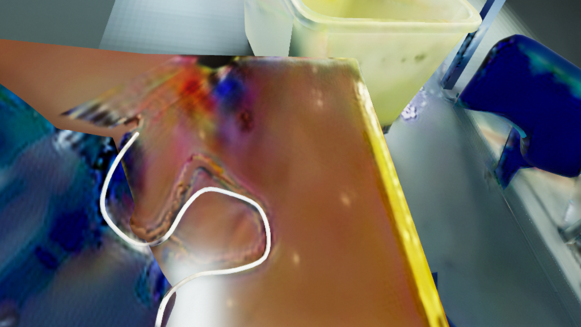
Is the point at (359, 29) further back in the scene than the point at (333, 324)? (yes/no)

Yes

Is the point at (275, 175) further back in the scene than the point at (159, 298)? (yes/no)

Yes

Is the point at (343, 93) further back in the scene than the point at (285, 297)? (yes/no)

Yes

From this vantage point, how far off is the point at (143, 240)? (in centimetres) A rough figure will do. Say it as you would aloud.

Forty-four centimetres

